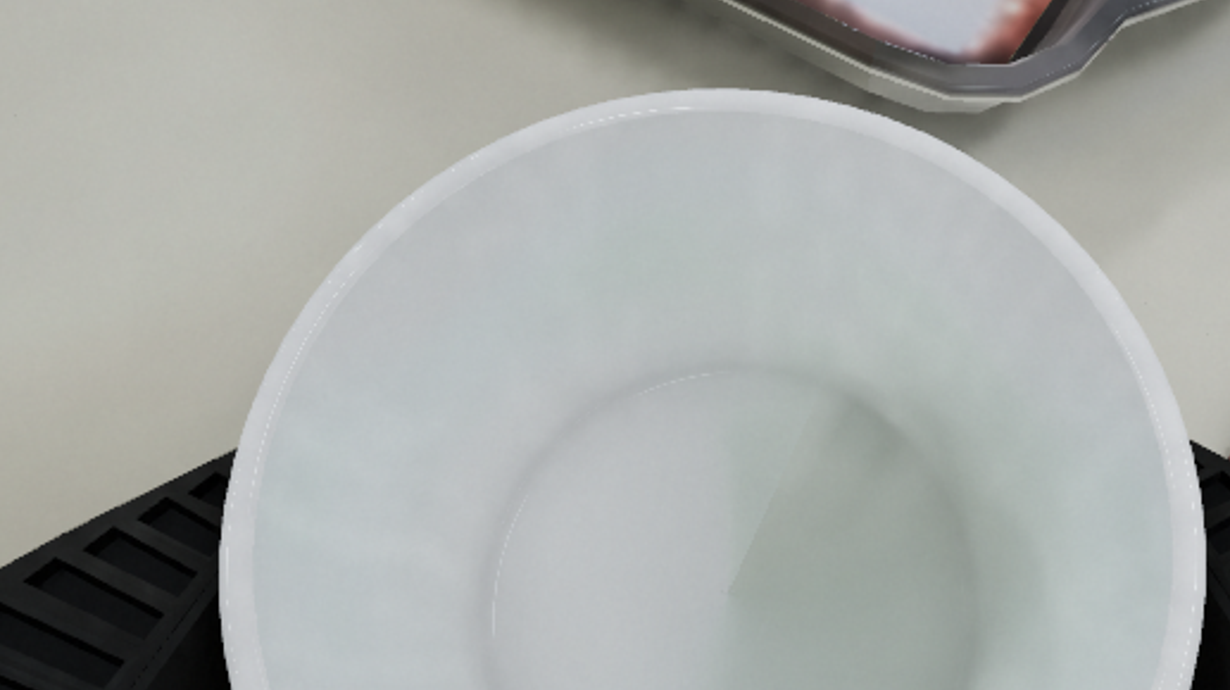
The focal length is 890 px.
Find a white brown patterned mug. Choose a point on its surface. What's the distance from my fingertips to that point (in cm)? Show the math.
Where the fingertips would meet: pixel (726, 458), depth ~ 11.0 cm
White brown patterned mug: pixel (762, 403), depth ~ 13.3 cm
Forward = object depth - fingertip depth = 13.3 - 11.0 = 2.3 cm
Right of the fingertips ~ 0.5 cm
Down from the fingertips ~ -0.7 cm
Distance = sqrt(forward**2 + right**2 + down**2) = sqrt(2.3**2 + 0.5**2 + (-0.7)**2) = 2.5 cm
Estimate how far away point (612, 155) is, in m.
0.090
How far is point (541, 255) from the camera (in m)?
0.099
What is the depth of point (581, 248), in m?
0.102
